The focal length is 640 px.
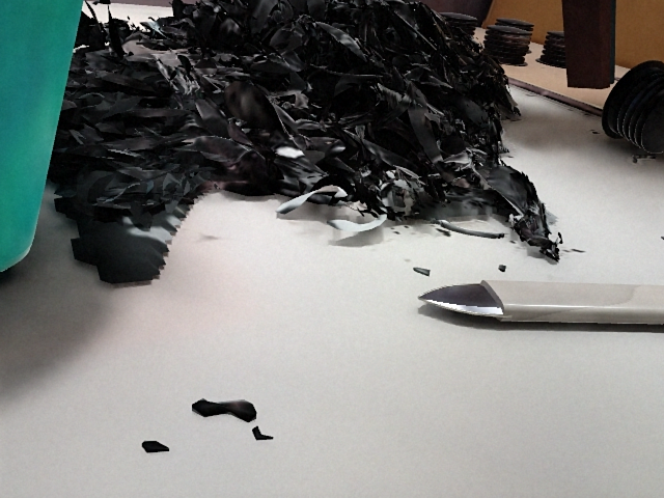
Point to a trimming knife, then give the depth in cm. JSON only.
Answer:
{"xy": [512, 297], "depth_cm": 13.6}

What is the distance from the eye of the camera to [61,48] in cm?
10.9

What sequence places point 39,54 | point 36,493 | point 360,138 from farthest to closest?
point 360,138
point 39,54
point 36,493

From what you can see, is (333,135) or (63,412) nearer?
(63,412)

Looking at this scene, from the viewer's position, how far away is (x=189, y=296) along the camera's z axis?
0.427 ft

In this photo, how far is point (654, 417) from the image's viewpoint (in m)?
0.11

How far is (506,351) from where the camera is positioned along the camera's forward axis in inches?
4.98

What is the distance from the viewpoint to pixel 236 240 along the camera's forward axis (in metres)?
0.16

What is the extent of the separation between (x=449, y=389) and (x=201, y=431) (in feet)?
0.14

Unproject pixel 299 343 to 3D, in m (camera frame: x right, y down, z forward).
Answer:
(-0.006, 0.018, 0.120)

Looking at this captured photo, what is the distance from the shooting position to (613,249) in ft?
0.59

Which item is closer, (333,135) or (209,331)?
(209,331)

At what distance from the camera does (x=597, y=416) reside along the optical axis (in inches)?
4.38

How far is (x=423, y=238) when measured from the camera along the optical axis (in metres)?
0.17

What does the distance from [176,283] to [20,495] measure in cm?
5.8

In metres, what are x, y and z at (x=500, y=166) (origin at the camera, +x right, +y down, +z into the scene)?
(0.053, -0.026, 0.203)

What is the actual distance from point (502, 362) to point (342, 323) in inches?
1.25
